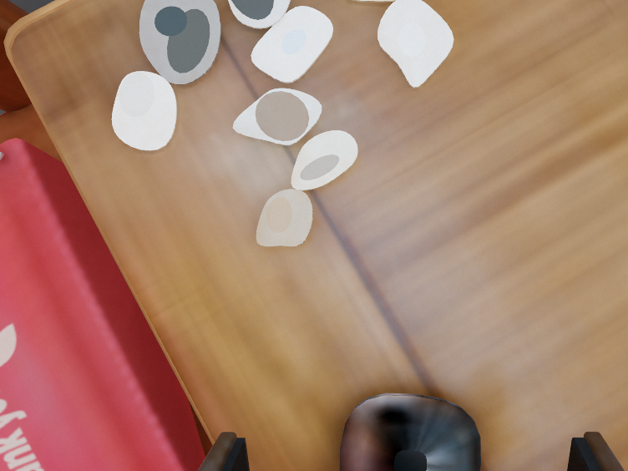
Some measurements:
depth of the white sticker @ (397, 32):
198 millimetres
measured depth of pixel (128, 348):
319 millimetres
pixel (351, 141) observed depth:
195 millimetres
the glossy black container @ (408, 444) camera distance:
154 millimetres
Euclidean pixel (187, 75)–the glossy black container @ (408, 444):
170 millimetres
measured distance the white sticker @ (397, 32) to pixel (86, 436):
291 millimetres
line length pixel (35, 285) to pixel (37, 159):
79 millimetres
